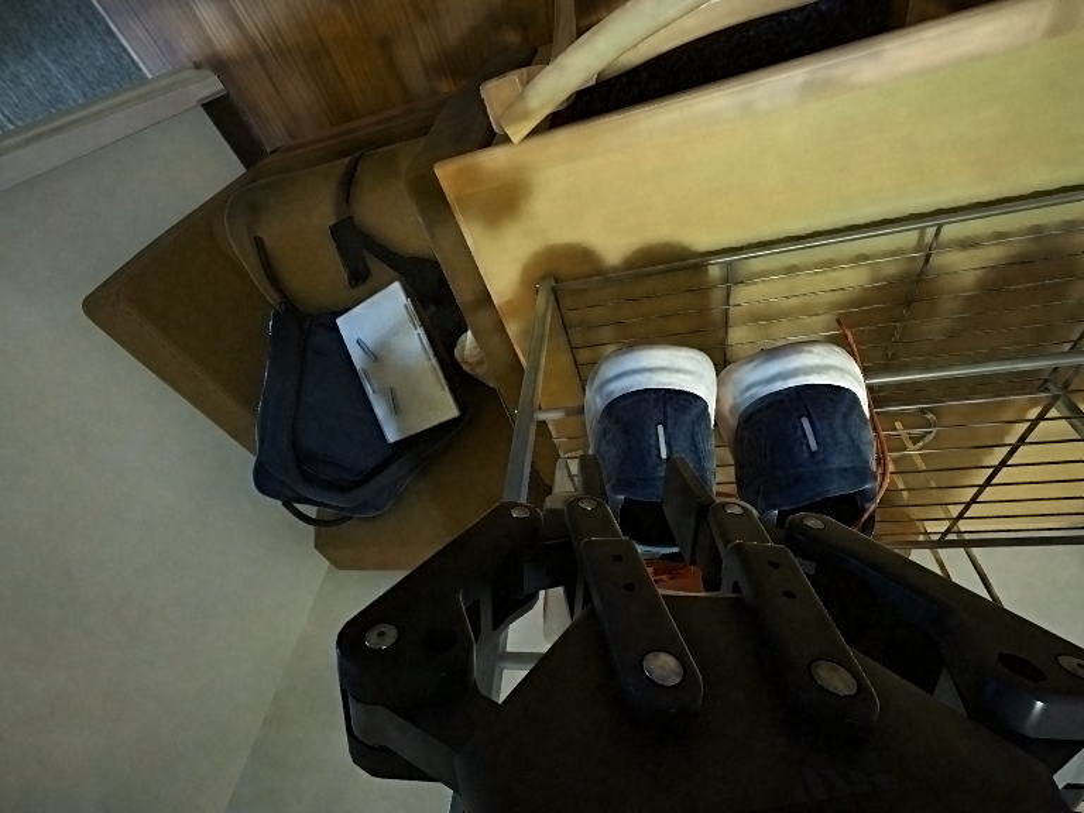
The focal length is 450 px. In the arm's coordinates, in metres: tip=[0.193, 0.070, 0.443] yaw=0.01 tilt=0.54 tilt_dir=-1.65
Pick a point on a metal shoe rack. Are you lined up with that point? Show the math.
Metal shoe rack: pixel (525, 442)
Spot straight below the gripper: (615, 136)
Error right in the picture ≈ -0.058 m
Error up in the picture ≈ -0.151 m
Picture right, in the arm's axes = (cos(yaw), sin(yaw)) = (cos(0.01), sin(0.01)) = (1.000, 0.010)
Picture up, in the arm's axes = (-sin(yaw), cos(yaw)) = (-0.010, 1.000)
Move = error right × picture right + error up × picture up = -0.058 × (1.000, 0.010) + (-0.151) × (-0.010, 1.000) = (-0.056, -0.152) m
Goal = tip + move = (0.193, 0.070) + (-0.056, -0.152) = (0.137, -0.082) m
Distance to move = √((-0.056)² + (-0.152)²) = 0.162 m
Lined up (within 0.02 m)? 0.162 ≥ 0.02, so no
